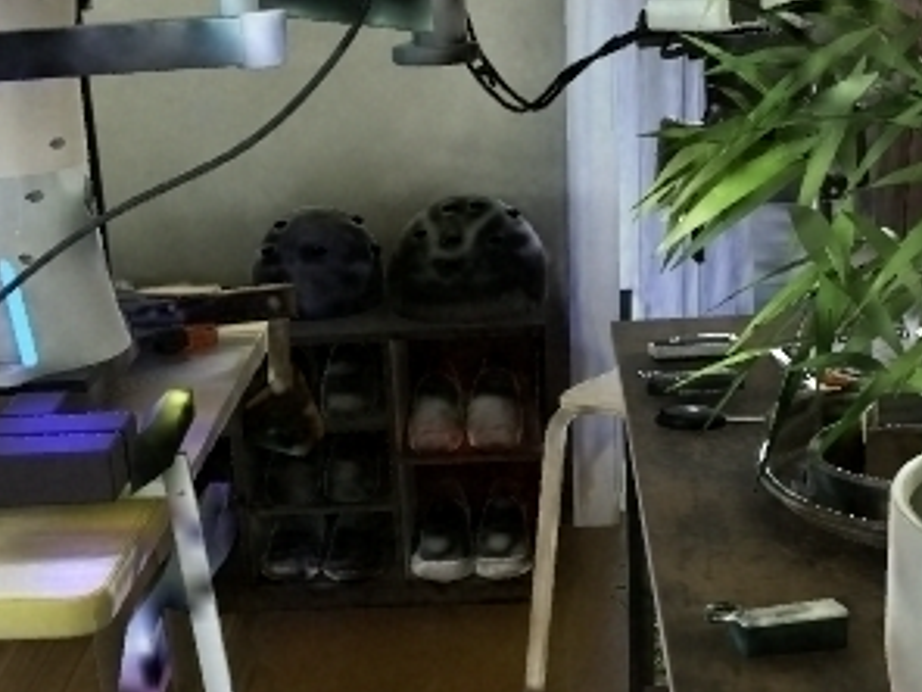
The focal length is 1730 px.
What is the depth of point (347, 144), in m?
2.883
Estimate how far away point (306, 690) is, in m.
2.574
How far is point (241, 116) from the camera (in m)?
2.876
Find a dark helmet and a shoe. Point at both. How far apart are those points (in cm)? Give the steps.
Dark helmet: pixel (434, 285), depth ≈ 262.9 cm
Shoe: pixel (347, 550), depth ≈ 282.2 cm
Gap in the image plane ≈ 42.2 cm
Depth gap = 282.2 − 262.9 = 19.3 cm
Total distance = √(gap in the image plane² + depth gap²) = √(42.2² + 19.3²) = 46.4 cm
